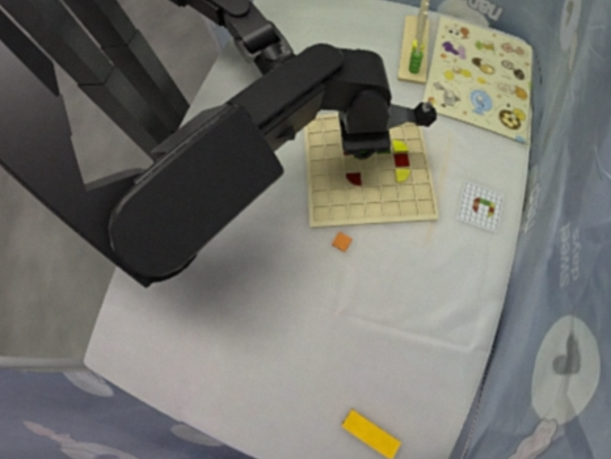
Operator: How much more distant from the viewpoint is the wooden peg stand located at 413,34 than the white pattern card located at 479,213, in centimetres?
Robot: 12.8 centimetres.
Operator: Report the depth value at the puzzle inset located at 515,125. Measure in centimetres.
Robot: 62.1 centimetres.
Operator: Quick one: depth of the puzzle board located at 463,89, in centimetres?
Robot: 65.7 centimetres.
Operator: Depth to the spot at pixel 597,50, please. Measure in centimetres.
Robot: 31.2 centimetres.
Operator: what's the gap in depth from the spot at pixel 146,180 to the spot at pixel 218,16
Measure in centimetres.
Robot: 32.4 centimetres.
